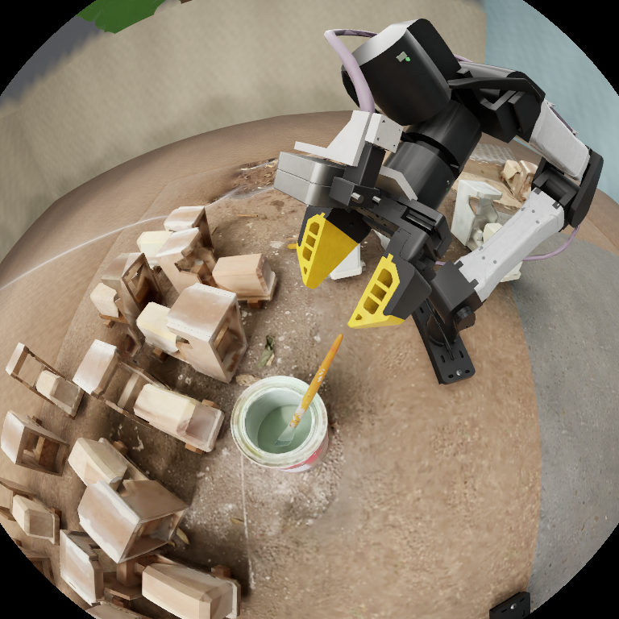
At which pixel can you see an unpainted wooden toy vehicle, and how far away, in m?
[184, 419], 0.331 m

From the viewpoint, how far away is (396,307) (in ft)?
0.533

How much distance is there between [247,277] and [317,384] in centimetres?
34.8

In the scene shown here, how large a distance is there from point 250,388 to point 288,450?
14.2 cm

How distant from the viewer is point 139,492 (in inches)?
10.26

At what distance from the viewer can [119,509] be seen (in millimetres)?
191

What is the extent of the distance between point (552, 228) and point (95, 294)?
3.255 feet

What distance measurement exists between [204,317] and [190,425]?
0.166 metres

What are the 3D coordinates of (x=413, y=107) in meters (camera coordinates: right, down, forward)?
(0.068, -0.133, 0.125)

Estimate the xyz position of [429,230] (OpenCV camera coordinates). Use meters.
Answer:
(0.075, -0.049, 0.145)

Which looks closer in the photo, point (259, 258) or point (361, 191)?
point (361, 191)

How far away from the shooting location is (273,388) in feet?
1.045

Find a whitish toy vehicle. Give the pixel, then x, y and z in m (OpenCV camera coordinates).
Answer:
(478, 234), at (0.461, -0.204, 0.584)

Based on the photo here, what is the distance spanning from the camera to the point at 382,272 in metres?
0.166

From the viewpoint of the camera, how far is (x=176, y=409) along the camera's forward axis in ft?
1.115

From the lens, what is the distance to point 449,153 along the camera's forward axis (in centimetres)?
14.9

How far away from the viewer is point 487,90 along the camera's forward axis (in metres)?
0.114

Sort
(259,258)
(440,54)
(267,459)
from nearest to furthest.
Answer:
(440,54) < (267,459) < (259,258)
